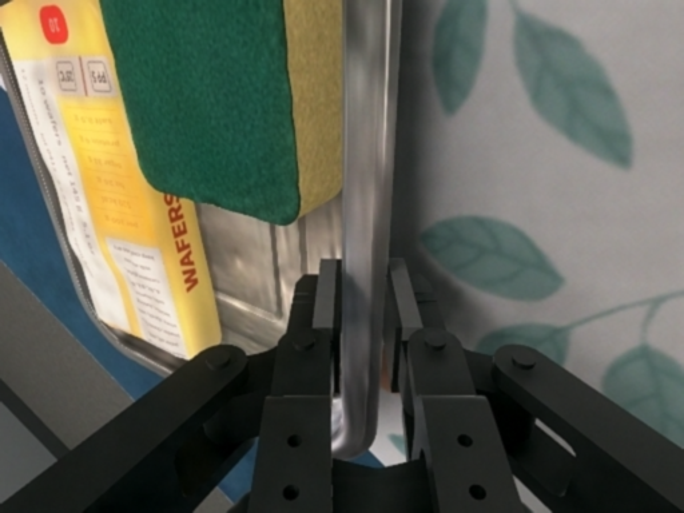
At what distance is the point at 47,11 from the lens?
0.15 meters

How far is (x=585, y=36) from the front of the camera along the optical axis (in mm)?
113

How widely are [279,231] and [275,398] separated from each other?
95 mm

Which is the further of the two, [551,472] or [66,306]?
[66,306]

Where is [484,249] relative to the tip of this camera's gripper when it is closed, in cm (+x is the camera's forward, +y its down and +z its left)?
(0.9, -1.5, -4.1)

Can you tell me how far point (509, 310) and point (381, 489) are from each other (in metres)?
0.10

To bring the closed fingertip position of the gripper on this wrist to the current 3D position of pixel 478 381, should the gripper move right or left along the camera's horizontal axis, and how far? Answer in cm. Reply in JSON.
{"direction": "right", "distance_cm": 2.4}

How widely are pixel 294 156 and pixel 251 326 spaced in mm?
113

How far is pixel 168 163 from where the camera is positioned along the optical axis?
142mm

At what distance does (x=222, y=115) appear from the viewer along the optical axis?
121mm

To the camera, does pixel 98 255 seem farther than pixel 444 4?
Yes

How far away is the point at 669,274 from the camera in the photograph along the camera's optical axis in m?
0.13

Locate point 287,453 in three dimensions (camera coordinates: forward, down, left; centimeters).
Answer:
(7.3, 3.2, 0.9)

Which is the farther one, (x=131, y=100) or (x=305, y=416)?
(x=131, y=100)

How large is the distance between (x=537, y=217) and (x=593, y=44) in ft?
0.16

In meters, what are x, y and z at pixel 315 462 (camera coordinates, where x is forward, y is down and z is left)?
(0.071, 0.032, 0.004)

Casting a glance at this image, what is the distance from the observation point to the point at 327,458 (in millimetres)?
72

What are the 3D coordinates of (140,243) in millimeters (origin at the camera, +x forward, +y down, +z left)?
(181, -5, 80)

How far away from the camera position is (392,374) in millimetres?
118

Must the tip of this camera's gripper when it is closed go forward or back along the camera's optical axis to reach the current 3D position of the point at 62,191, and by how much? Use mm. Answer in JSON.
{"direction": "forward", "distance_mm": 58}

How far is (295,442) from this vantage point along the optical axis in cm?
7.7

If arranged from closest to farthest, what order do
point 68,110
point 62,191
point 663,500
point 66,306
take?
1. point 663,500
2. point 68,110
3. point 62,191
4. point 66,306

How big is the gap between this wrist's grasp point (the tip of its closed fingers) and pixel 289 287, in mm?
49

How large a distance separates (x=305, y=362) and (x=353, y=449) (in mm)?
93

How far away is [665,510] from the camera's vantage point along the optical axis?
0.07 meters

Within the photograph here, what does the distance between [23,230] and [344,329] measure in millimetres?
258

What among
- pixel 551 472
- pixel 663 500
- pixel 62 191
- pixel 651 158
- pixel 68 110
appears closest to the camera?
pixel 663 500
